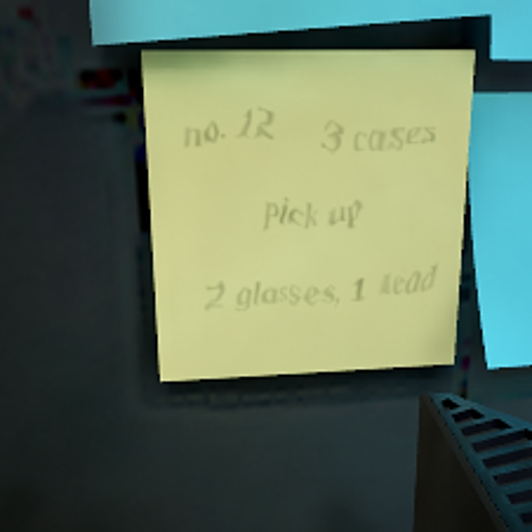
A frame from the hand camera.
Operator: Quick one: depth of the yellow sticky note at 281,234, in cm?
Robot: ~19.8 cm
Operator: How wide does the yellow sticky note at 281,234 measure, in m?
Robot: ~0.076 m
